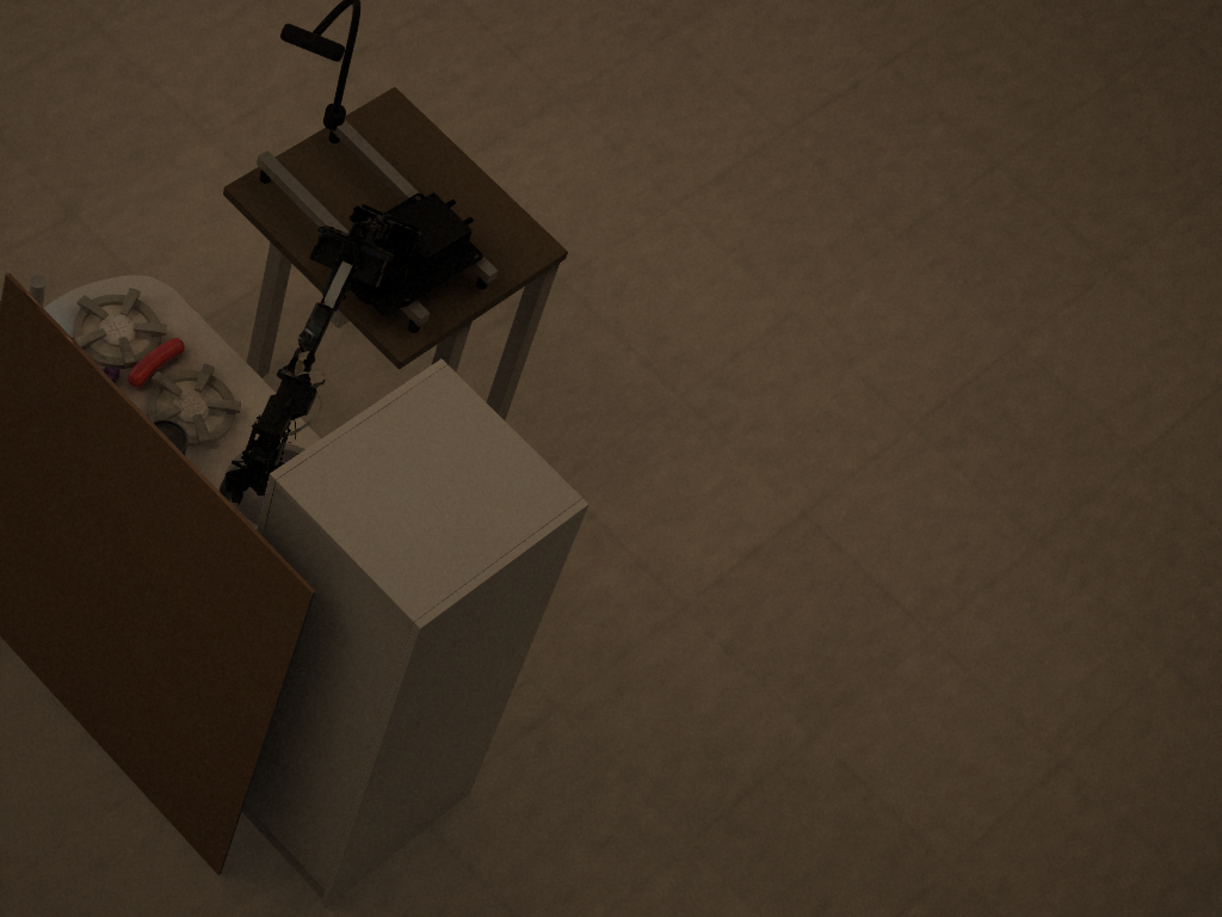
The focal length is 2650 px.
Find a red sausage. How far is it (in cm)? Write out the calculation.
Position in the image: (137, 370)
Opposite edges: (128, 383), (181, 340)
Size in the image = sqrt((181 - 128)**2 + (383 - 340)**2) = 68 px
Real size ~ 10.6 cm
Distance = focal length * real size / size in the image = 2650 * 10.6 / 68 = 413.1 cm
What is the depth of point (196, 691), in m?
3.793
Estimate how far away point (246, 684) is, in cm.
367.3
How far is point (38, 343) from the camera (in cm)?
361.0
